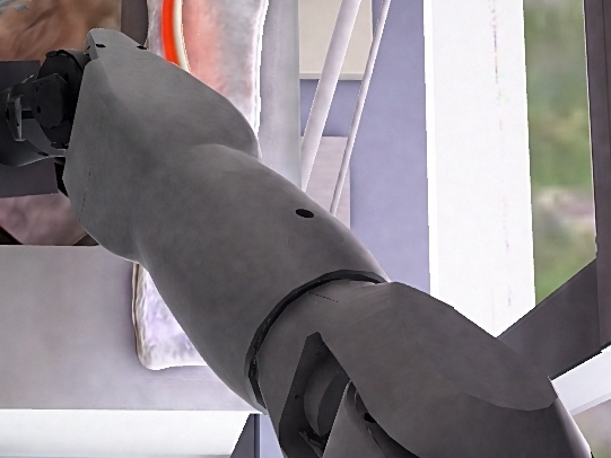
Please verify whether the lens is less than 4 m from the long thin pole at pixel (329, 159). -> yes
Please verify whether the lens is less than 1.6 m from the point at (70, 212). -> yes
Please verify whether the lens is less than 2 m from the point at (54, 205). -> yes
Please verify whether the lens is less than 2 m from the point at (35, 172). -> yes
Please verify whether the lens is less than 1 m from the point at (396, 320). -> yes
Please verify whether the lens is less than 2.3 m from the point at (46, 99). -> yes
Please report the distance between the lens and the point at (355, 126). [metres] Round it. Digits only. -> 1.72
